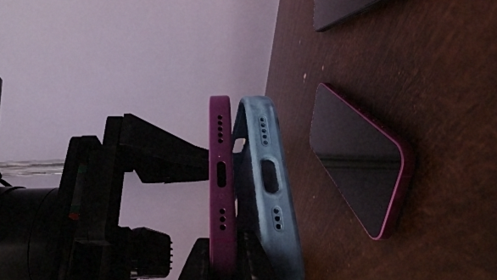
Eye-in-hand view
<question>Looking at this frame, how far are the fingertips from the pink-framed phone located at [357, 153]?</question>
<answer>My estimate: 15.5 cm.</answer>
